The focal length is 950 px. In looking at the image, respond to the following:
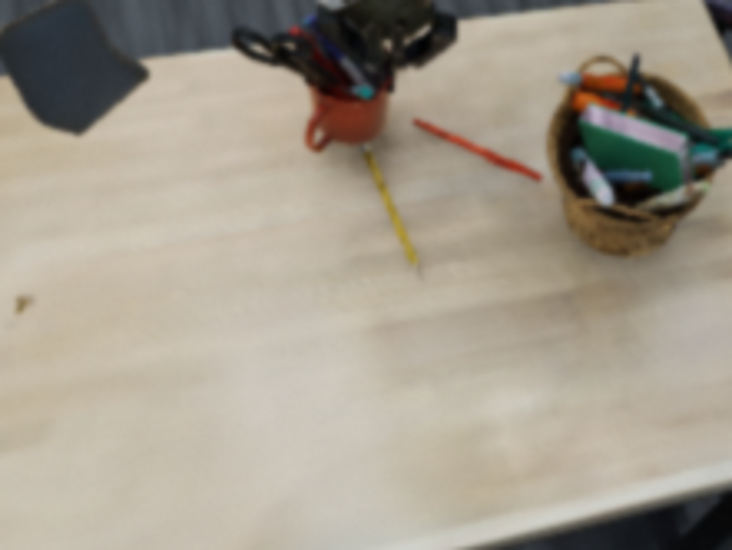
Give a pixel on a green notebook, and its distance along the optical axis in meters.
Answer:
(640, 147), 0.824 meters

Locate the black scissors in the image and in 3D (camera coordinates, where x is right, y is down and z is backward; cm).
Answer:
[332, 81], at (-2.9, -18.3, -92.8)

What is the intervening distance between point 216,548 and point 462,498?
0.690ft

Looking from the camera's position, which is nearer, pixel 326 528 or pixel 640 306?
pixel 326 528

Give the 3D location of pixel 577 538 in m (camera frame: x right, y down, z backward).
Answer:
(0.408, 0.512, -1.800)

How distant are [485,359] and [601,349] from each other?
115mm

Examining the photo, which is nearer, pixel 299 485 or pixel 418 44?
pixel 299 485

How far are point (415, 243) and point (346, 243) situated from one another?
0.226 feet

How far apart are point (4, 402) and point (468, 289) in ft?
1.396

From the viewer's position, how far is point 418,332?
3.026 ft

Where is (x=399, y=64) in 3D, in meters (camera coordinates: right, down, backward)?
(0.033, -0.198, -0.915)

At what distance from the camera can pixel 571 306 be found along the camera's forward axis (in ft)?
3.052

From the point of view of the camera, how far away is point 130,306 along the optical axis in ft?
3.108

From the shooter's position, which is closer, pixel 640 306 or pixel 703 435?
pixel 703 435

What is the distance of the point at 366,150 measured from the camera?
102.0cm

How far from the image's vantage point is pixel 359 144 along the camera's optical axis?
3.266 feet

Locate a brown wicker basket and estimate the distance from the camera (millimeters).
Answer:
(607,240), 927 millimeters

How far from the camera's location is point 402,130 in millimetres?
1041

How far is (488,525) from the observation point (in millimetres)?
828

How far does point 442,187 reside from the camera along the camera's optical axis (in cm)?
100.4
